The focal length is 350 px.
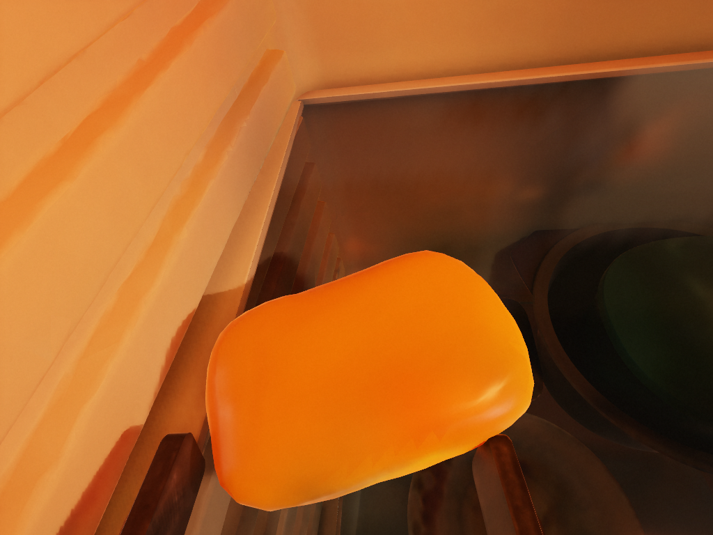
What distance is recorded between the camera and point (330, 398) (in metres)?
0.09

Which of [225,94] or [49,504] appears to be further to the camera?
[225,94]

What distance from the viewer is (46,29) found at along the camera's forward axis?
87 mm

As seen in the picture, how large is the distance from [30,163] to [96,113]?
2.6 cm

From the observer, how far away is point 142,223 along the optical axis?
0.12 metres

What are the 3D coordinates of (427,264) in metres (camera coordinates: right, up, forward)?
(0.024, 0.001, 0.117)

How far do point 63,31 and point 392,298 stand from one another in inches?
4.52

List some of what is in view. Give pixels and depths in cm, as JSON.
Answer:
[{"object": "rounded orange block", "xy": [431, 365], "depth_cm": 9.6}]

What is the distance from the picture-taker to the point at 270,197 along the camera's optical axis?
8.15 inches

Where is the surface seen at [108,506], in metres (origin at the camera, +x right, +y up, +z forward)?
(-0.086, -0.083, 0.120)

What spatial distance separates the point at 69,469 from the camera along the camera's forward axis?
0.319 ft

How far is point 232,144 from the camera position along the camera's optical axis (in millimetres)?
172

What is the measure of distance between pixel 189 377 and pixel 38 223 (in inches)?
3.21

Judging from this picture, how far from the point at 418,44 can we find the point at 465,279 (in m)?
0.22

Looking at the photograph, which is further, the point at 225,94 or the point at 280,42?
the point at 280,42

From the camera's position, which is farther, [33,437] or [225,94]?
[225,94]

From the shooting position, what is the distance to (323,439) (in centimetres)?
8.9

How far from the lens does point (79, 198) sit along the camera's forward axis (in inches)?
3.81
